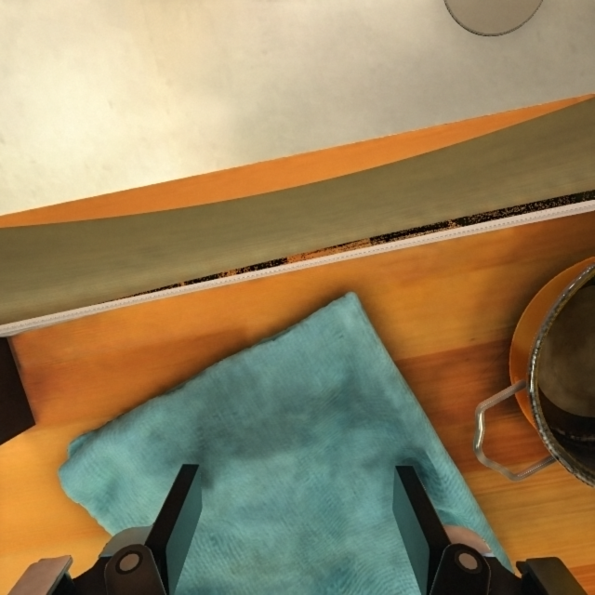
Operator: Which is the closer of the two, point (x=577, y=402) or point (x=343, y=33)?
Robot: Point (x=577, y=402) sits closer.
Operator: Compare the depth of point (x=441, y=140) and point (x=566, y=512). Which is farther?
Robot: Point (x=566, y=512).
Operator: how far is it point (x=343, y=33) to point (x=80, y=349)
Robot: Estimated: 74.4 cm.
